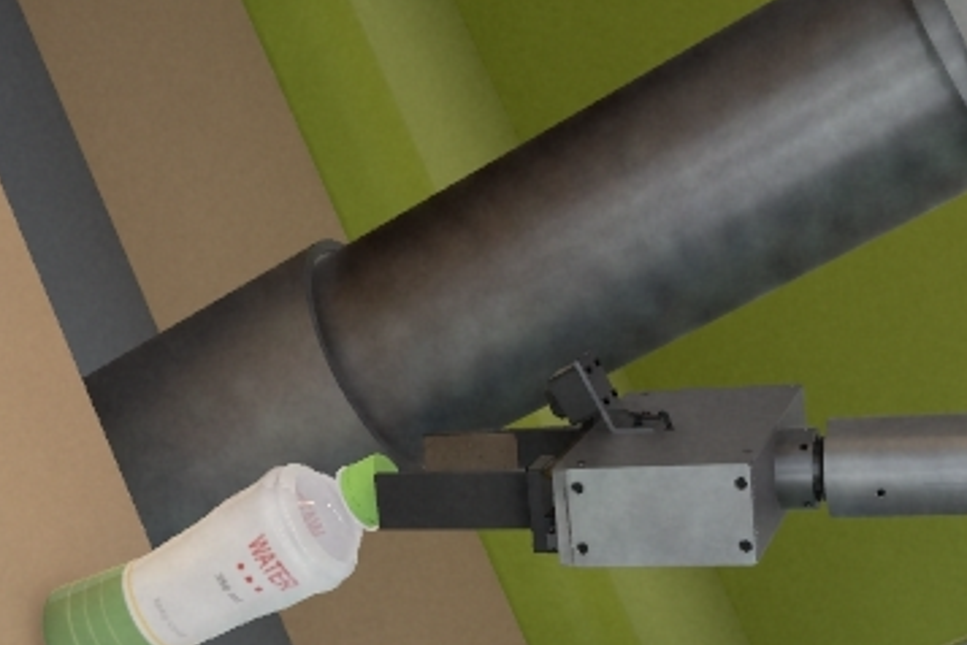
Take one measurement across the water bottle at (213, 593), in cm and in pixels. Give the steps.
Actual size ~ 5.3 cm
Opposite edges: (181, 533), (233, 628)
Apparent size = sqrt((233 - 181)**2 + (628 - 533)**2) = 108 px
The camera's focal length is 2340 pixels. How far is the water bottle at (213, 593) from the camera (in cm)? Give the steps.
Depth = focal length * actual size / apparent size = 2340 * 5.3 / 108 = 114.8 cm
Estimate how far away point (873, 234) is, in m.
1.217
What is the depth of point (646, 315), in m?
1.249
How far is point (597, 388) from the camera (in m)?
1.038
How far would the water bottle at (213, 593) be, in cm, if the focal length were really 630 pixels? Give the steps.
Depth = focal length * actual size / apparent size = 630 * 5.3 / 108 = 30.9 cm
